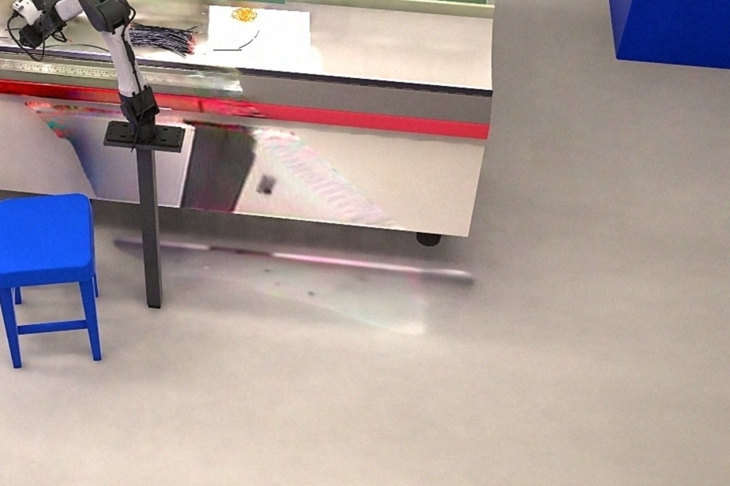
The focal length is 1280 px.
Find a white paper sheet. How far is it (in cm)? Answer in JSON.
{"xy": [294, 50], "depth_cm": 371.7}
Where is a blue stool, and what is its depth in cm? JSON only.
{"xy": [66, 248], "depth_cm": 354.0}
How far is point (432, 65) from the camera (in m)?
3.673
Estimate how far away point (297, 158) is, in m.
3.773
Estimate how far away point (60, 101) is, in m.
3.754
